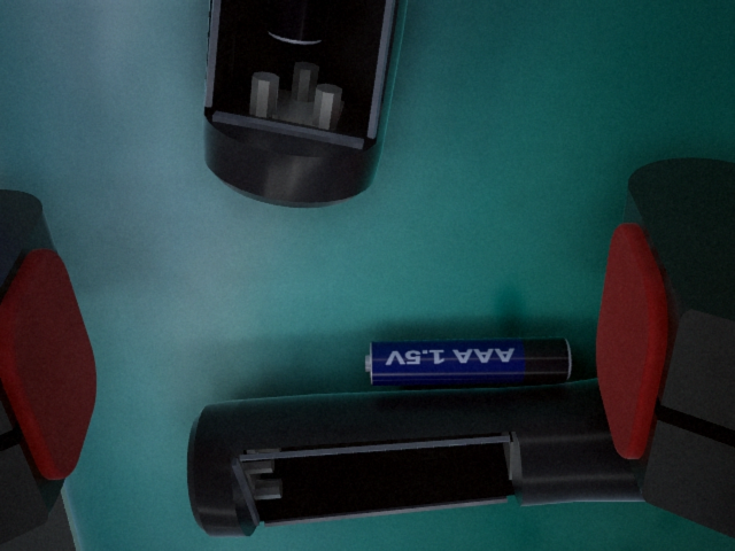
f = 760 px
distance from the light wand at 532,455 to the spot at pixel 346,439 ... 3.9 cm.
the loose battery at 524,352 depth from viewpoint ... 16.3 cm.
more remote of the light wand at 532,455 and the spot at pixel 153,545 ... The spot at pixel 153,545.
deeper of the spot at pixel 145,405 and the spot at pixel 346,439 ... The spot at pixel 145,405.
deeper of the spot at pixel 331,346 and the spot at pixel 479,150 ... The spot at pixel 331,346.
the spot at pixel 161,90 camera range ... 13.9 cm.
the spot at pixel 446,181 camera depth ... 15.0 cm.
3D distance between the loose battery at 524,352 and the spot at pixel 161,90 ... 9.1 cm.
